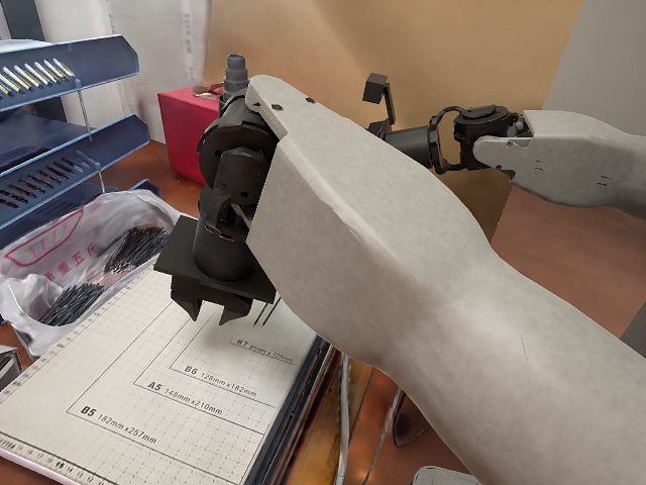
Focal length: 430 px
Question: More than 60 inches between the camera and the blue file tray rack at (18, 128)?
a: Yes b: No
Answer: b

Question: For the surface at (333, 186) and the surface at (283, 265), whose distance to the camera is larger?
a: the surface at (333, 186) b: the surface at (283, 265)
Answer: b

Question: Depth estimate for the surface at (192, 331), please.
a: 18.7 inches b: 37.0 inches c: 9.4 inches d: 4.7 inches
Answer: a

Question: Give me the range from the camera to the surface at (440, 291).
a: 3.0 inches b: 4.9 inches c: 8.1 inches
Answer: c

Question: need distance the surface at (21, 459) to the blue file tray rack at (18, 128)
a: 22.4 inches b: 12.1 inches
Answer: a

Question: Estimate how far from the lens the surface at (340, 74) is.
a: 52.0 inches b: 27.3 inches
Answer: b

